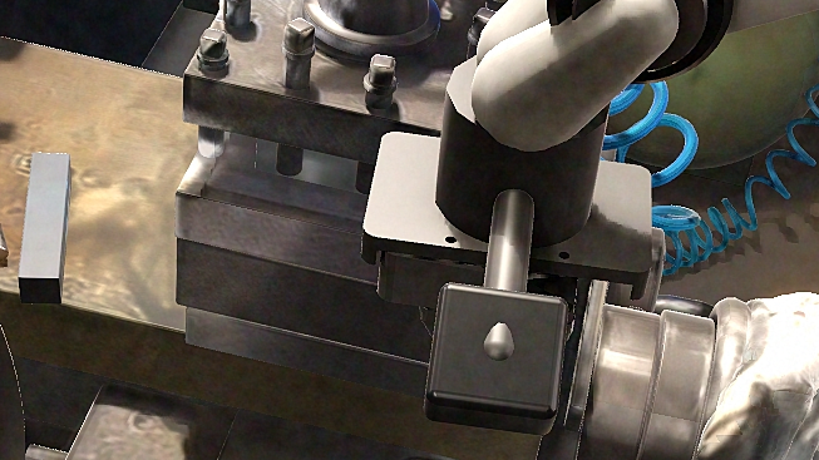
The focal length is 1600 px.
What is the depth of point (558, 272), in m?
0.558
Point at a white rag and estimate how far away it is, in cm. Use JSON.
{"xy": [783, 448], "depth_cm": 84.9}
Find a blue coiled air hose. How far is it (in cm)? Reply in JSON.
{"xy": [676, 216], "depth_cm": 119.3}
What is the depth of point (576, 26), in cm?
49.3
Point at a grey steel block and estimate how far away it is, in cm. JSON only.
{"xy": [44, 230], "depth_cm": 82.2}
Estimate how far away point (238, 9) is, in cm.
72.0
